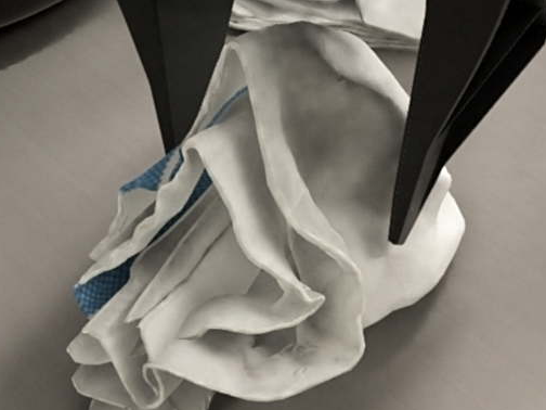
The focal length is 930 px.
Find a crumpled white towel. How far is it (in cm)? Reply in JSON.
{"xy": [302, 260], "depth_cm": 25.8}
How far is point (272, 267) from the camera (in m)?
0.237
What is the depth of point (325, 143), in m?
0.276
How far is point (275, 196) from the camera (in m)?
0.235
